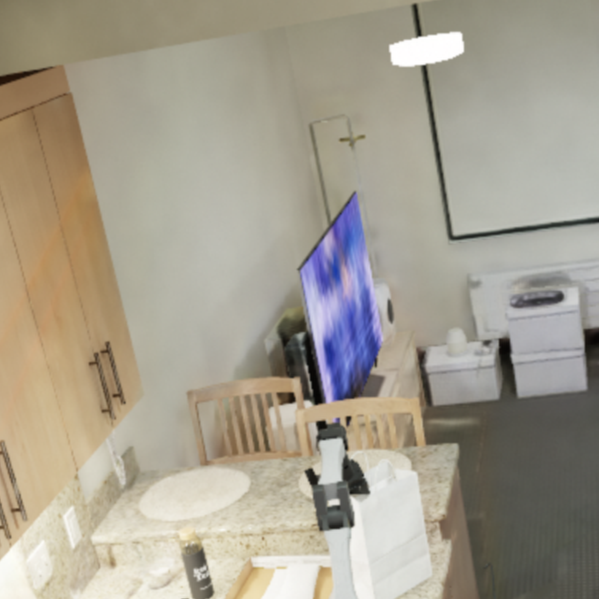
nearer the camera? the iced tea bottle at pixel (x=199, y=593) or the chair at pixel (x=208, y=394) The iced tea bottle
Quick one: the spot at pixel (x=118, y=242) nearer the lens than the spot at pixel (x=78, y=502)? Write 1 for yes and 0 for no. 0
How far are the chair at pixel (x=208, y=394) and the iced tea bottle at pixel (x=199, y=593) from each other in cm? ~133 centimeters
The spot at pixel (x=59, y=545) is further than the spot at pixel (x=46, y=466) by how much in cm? ~64 centimeters
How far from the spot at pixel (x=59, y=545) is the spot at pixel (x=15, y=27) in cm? ~154 centimeters
